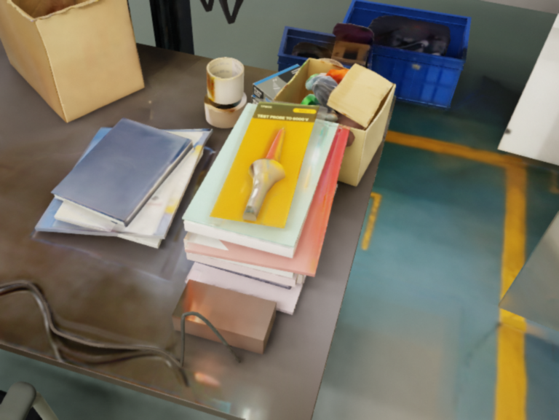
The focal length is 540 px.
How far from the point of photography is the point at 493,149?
7.978 feet

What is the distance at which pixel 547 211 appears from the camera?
219.4 cm

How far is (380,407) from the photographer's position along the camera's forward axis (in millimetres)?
1626

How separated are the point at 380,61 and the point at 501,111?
2.129 feet

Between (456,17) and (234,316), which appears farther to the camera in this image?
(456,17)

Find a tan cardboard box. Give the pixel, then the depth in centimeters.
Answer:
[362,95], 109.7 centimeters

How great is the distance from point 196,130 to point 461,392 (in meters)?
1.148

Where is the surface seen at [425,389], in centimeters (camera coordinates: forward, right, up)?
(166.8, 45.1, -55.4)

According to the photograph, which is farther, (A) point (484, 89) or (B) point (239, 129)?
(A) point (484, 89)

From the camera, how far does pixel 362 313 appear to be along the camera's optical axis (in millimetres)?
1838

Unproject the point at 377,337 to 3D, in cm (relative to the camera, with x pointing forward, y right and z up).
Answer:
(178.0, 32.2, -42.1)

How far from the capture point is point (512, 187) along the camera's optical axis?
227.8cm

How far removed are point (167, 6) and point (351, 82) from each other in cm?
94.0

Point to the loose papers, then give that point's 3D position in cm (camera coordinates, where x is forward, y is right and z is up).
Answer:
(90, 220), at (102.8, -35.9, -2.0)

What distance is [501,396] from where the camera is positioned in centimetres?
166.4

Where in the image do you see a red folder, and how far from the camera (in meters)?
(299,261), 0.854 meters

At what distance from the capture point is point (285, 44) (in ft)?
8.137

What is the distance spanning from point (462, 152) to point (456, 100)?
38.9 centimetres

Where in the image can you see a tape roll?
(226, 84)

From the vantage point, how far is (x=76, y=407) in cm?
158.8

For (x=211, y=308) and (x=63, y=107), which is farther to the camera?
(x=63, y=107)

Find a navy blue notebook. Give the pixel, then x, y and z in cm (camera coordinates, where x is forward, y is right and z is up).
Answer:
(127,190), at (105.2, -29.7, 3.8)
